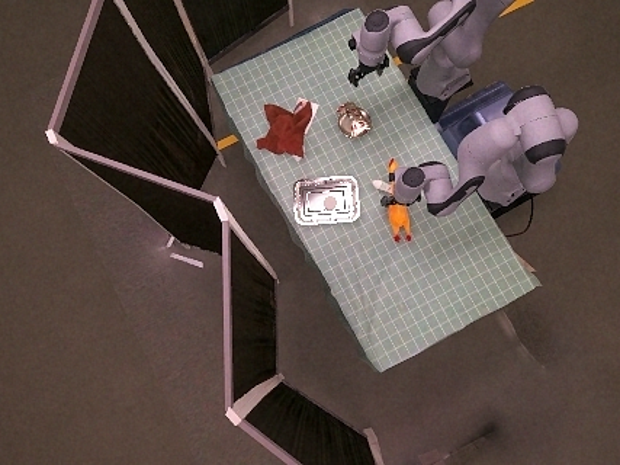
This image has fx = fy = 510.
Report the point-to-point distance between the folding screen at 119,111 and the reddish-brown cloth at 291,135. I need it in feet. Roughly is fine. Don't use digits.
two feet
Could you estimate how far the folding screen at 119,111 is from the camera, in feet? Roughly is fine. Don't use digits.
five feet
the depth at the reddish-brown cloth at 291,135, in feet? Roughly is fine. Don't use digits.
seven feet
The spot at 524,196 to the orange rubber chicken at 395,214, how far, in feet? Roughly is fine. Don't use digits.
three feet
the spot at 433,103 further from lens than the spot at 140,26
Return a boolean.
true
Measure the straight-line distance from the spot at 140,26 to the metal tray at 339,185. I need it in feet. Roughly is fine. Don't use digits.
three feet
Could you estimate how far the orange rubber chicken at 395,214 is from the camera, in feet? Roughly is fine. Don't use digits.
six feet
